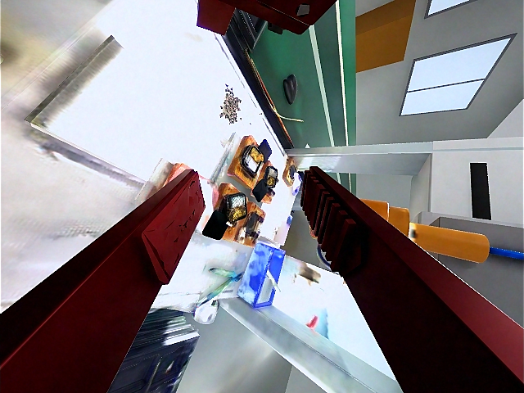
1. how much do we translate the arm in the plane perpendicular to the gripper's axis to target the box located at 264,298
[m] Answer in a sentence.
Move the gripper 0.019 metres right and 0.413 metres down.
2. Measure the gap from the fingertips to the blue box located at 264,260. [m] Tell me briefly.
0.381 metres away.
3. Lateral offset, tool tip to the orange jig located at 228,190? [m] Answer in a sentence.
It comes to 0.043 metres left.
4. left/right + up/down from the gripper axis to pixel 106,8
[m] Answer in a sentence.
In the gripper's frame, pointing the fingers straight at pixel 106,8 calls for a shift of 0.154 metres left and 0.128 metres up.
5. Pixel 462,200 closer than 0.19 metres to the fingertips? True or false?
false
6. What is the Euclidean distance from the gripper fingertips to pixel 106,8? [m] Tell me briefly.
Something like 0.268 metres.
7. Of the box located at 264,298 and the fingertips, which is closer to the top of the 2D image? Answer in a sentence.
The fingertips are closer to the top edge than the box located at 264,298.
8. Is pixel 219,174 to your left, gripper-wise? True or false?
true
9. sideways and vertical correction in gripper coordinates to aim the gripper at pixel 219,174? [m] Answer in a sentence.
To center pixel 219,174 on the tool axis, the gripper moves 0.061 metres left and 0.063 metres down.
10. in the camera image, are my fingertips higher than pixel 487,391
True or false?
True.
